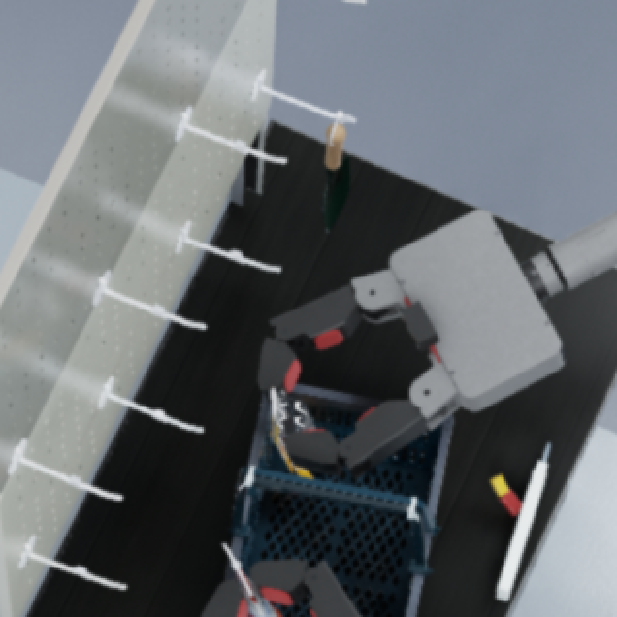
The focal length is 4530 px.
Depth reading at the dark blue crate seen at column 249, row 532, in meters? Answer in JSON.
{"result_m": 4.49}
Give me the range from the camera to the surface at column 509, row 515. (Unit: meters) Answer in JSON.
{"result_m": 4.67}
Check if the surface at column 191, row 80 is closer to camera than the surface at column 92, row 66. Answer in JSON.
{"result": true}
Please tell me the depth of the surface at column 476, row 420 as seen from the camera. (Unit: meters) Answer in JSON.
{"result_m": 4.71}
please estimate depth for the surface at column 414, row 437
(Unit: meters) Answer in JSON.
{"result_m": 4.48}
